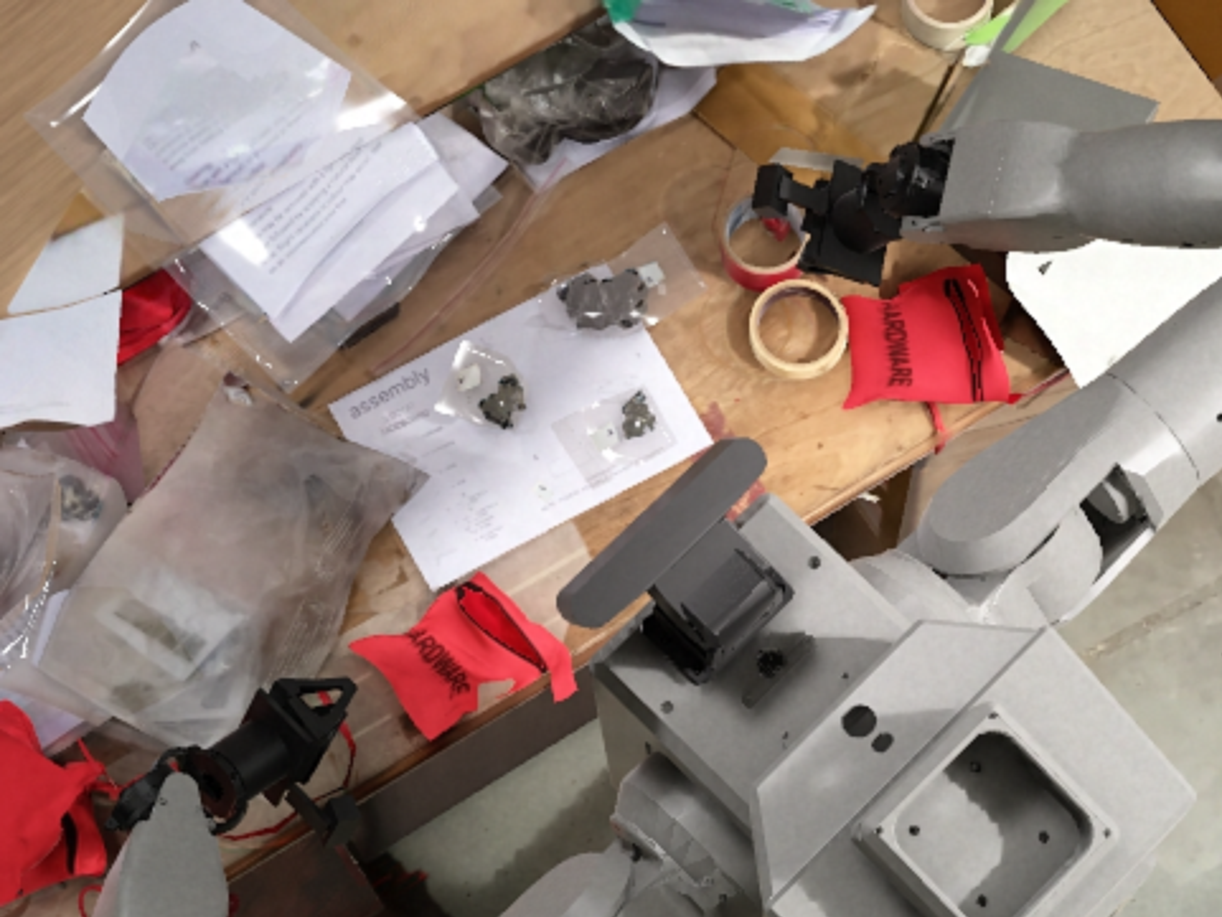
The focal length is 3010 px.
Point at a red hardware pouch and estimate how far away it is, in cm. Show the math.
Pixel: (903, 361)
Endpoints: (849, 344), (993, 339)
Size in pixels = sqrt((993 - 849)**2 + (344 - 339)**2) = 144 px
True size ~ 14.5 cm
Depth = focal length * true size / size in pixels = 3010 * 14.5 / 144 = 303.1 cm
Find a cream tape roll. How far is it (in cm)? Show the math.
Pixel: (943, 34)
Endpoints: (904, 25), (983, 25)
Size in pixels = 983 - 904 = 79 px
True size ~ 7.9 cm
Depth = focal length * true size / size in pixels = 3010 * 7.9 / 79 = 301.0 cm
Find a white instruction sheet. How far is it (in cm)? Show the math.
Pixel: (468, 463)
Endpoints: (471, 330), (569, 517)
Size in pixels = sqrt((569 - 471)**2 + (517 - 330)**2) = 211 px
True size ~ 21.1 cm
Depth = focal length * true size / size in pixels = 3010 * 21.1 / 211 = 301.0 cm
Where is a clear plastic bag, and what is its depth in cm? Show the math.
Pixel: (245, 100)
Endpoints: (127, 25), (401, 299)
Size in pixels = sqrt((401 - 127)**2 + (299 - 25)**2) = 387 px
True size ~ 36.0 cm
Depth = focal length * true size / size in pixels = 3010 * 36.0 / 387 = 280.0 cm
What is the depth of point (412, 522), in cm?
284.6
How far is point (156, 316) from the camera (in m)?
2.860
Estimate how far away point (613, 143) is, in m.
2.966
